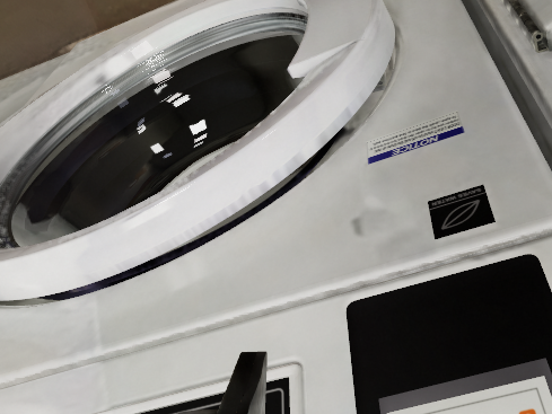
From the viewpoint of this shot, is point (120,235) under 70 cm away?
Yes
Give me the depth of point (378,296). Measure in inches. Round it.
12 in
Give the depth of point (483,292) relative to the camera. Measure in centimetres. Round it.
28 cm
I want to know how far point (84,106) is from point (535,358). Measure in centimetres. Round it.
67 cm
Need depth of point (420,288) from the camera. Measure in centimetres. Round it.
30 cm
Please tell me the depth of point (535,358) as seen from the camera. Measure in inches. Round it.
10 in
